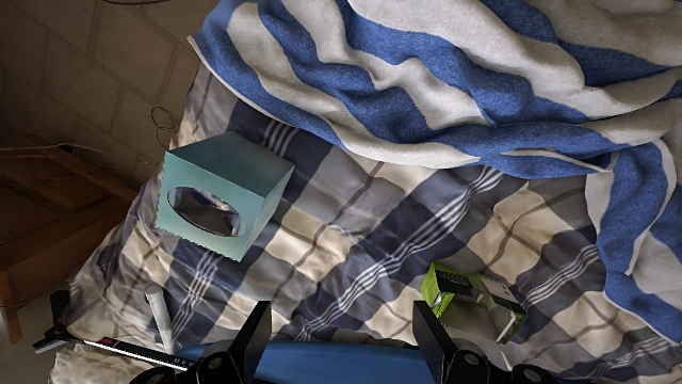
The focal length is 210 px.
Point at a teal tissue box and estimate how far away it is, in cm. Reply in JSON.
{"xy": [242, 190], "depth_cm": 23.3}
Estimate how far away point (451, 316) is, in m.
0.388
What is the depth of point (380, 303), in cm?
48.7
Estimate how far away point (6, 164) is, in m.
0.852
